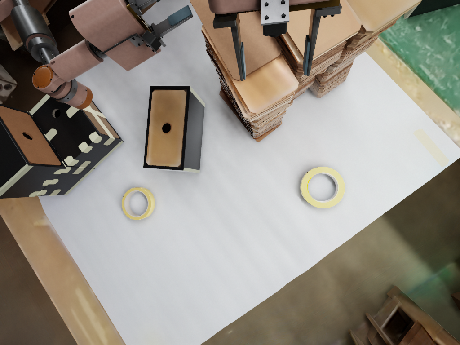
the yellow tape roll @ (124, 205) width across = 4.0 inches
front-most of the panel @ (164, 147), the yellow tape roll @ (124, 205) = the panel
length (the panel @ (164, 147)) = 7.6 inches
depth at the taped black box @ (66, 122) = 27.1 inches
